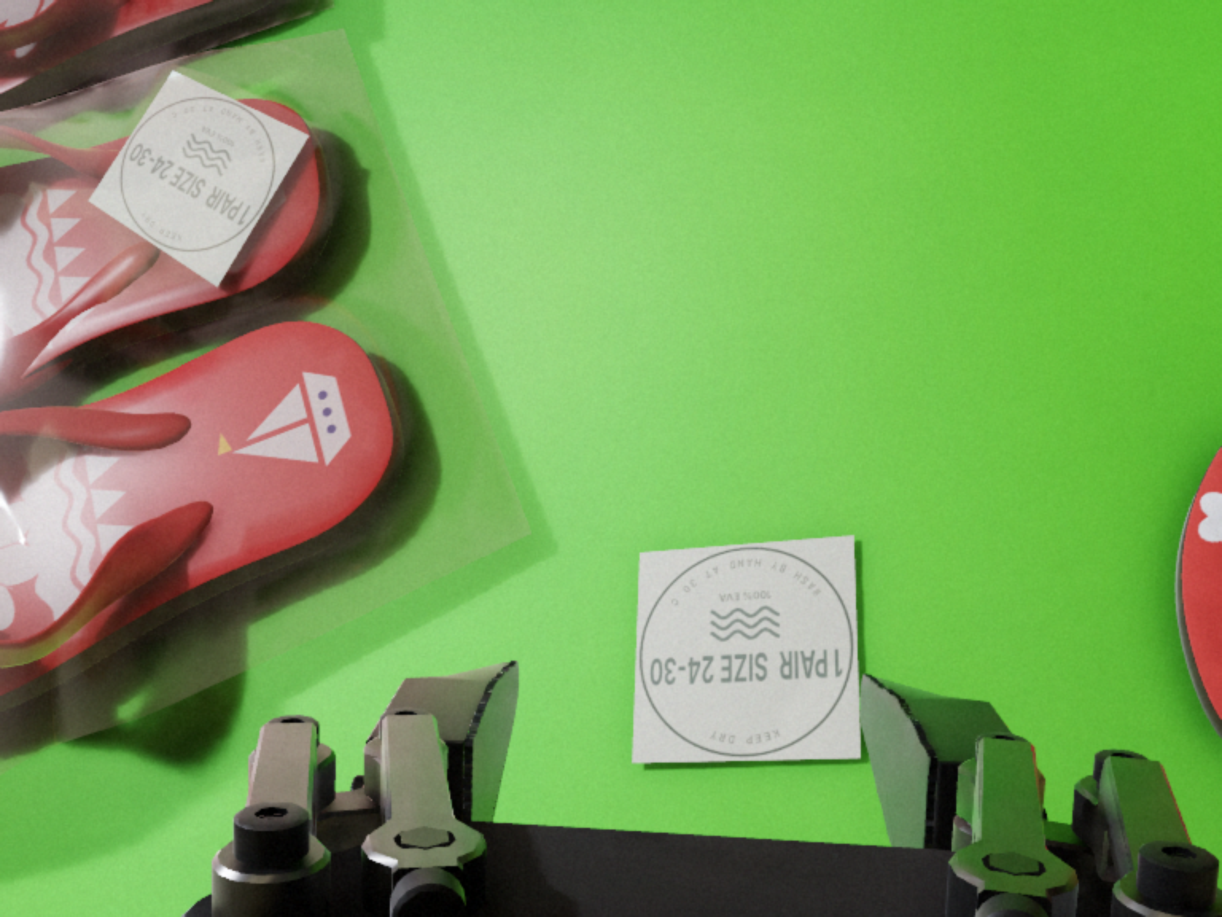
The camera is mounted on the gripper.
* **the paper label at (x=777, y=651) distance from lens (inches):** 12.6
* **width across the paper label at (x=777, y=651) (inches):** 1.9
